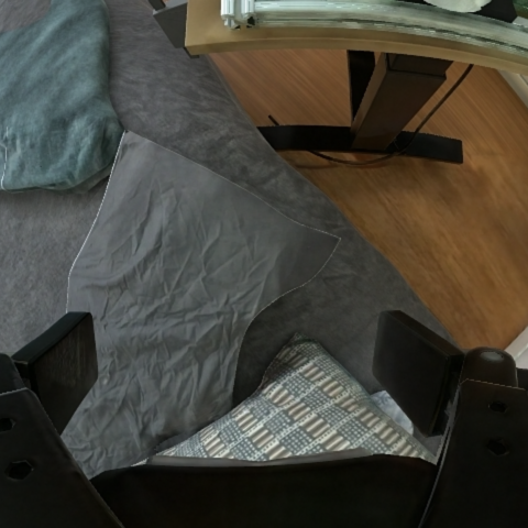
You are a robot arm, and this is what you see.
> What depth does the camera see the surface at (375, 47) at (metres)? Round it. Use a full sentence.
Looking through the camera, the surface at (375, 47) is about 0.34 m away.
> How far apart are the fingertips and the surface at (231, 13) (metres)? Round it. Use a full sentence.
The gap from the gripper tips to the surface at (231, 13) is around 0.36 m.
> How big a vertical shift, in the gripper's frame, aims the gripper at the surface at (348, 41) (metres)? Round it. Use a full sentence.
Seen from the wrist camera, the surface at (348, 41) sits off the gripper axis vertically, at 0.23 m up.
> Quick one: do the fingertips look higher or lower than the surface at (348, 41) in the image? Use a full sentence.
The fingertips are lower in the image.
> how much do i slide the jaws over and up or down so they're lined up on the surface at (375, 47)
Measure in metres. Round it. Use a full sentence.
To aim the arm at the surface at (375, 47), jog it 0.18 m right and 0.23 m up.
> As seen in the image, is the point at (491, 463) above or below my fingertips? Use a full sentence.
In the image, the point at (491, 463) is below the fingertips.
